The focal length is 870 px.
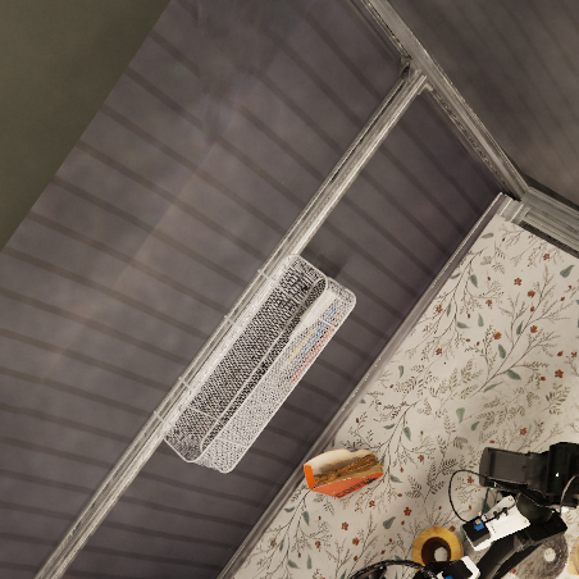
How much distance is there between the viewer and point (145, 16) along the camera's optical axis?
2.398m

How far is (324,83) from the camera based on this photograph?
1390mm

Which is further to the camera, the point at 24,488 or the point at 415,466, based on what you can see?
the point at 415,466

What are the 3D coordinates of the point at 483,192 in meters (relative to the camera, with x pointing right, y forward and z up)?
(0.408, 1.825, 0.203)

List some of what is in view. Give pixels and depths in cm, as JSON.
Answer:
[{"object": "orange coffee box", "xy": [338, 460], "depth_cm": 177.6}]

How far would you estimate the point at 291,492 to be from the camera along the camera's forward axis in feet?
6.160

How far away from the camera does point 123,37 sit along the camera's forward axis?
7.840ft

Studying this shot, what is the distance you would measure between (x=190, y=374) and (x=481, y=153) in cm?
72.3

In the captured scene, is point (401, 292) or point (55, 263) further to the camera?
point (401, 292)

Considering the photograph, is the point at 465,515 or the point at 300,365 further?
the point at 465,515

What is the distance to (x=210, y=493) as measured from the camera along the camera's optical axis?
176.9 centimetres

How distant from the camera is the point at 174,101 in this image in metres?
1.216

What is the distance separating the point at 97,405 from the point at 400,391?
66.1 centimetres

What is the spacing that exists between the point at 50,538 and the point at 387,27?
1.036 metres

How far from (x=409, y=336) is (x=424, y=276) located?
132mm

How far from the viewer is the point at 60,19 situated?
225.7 cm

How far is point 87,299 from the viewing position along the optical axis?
4.252 ft

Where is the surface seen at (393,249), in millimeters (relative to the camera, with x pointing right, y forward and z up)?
(209, 1737, 80)
